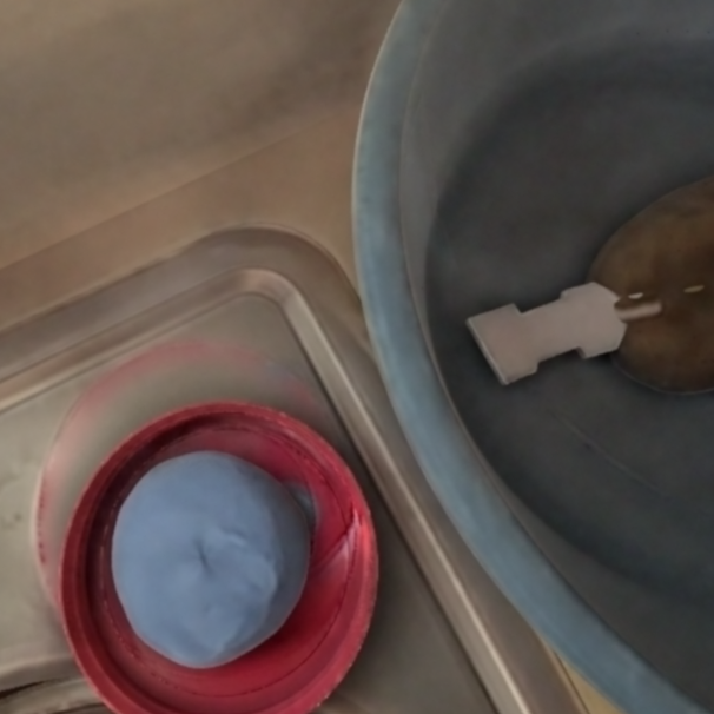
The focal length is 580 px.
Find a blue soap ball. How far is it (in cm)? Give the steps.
Location: (186, 531)
Edge pixels: (124, 503), (289, 613)
Span in pixels = sqrt((289 - 124)^2 + (613 - 503)^2) = 198 px
Physical span ≈ 5.4 cm
Depth = focal length * physical span / span in pixels = 580 * 5.4 / 198 = 15.8 cm
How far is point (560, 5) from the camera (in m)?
0.180
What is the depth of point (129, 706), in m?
0.155
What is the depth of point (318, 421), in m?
0.190
